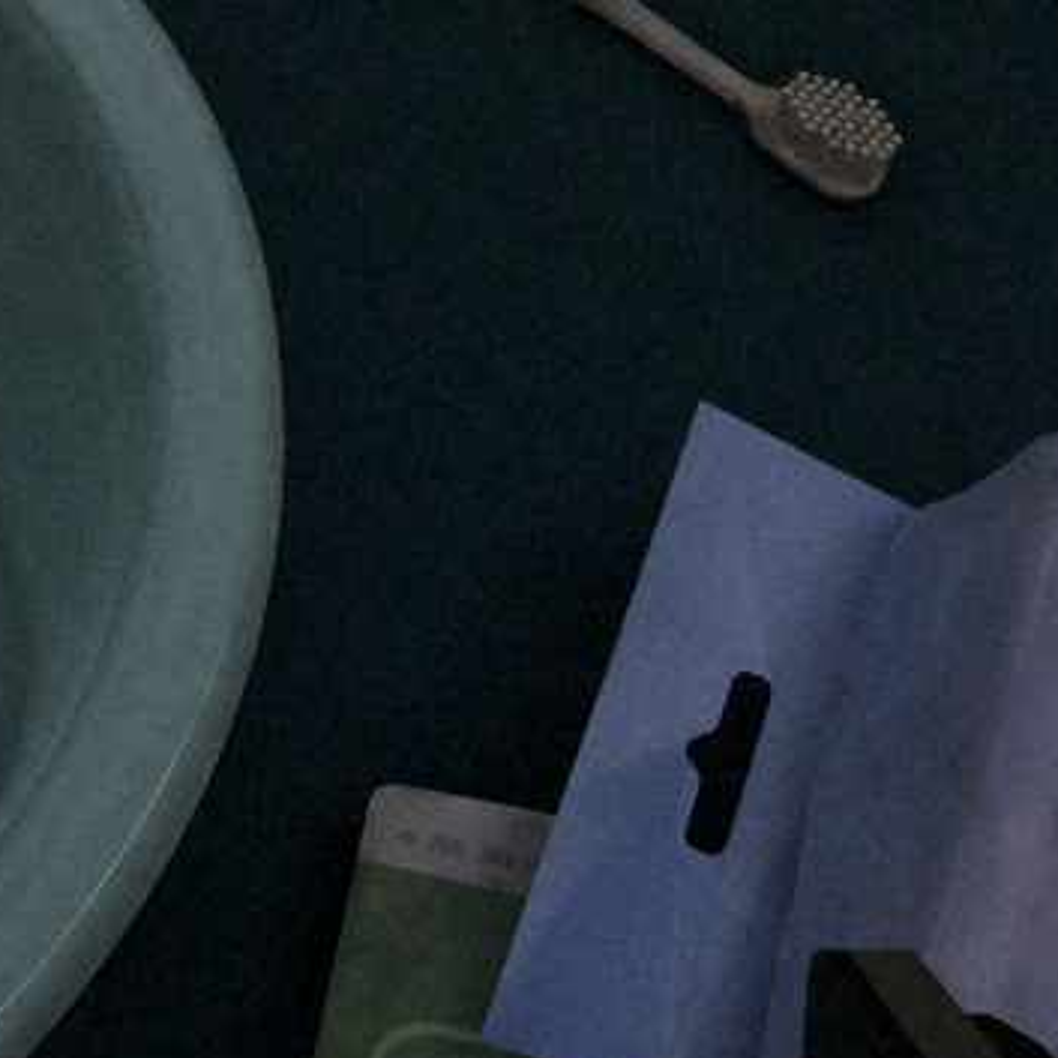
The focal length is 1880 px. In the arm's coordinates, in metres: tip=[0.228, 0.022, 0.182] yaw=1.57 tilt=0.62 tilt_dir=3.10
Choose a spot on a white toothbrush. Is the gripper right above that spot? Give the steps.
White toothbrush: at (840, 145)
Going straight down, the gripper lands: below the image
Error right in the image ≈ 0.113 m
Error up in the image ≈ 0.195 m
Image right, in the arm's axes = (cos(yaw), sin(yaw)) = (cos(1.57), sin(1.57)) = (0.001, 1.000)
Image up, in the arm's axes = (-sin(yaw), cos(yaw)) = (-1.000, 0.001)
Move = error right · image right + error up · image up = 0.113 · (0.001, 1.000) + 0.195 · (-1.000, 0.001) = (-0.195, 0.113) m
Target = tip + move = (0.228, 0.022) + (-0.195, 0.113) = (0.033, 0.135) m
Length of the move = √((-0.195)² + 0.113²) = 0.225 m
Lined up (within 0.02 m)? 0.225 ≥ 0.02, so no
